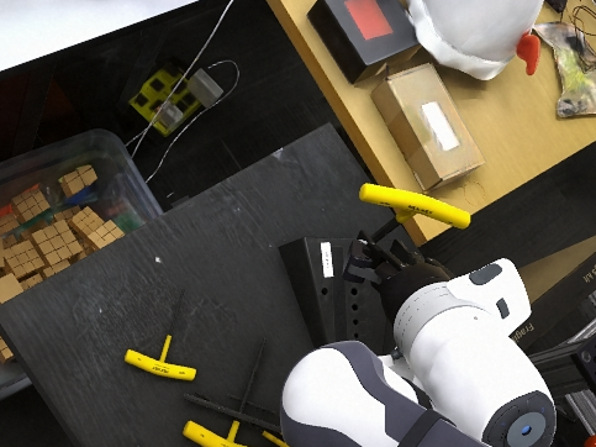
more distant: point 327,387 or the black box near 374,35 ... The black box near 374,35
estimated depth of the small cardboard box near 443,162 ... 107 centimetres
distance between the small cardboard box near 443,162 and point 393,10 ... 23 centimetres
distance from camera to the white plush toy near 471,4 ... 104 centimetres
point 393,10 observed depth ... 112 centimetres
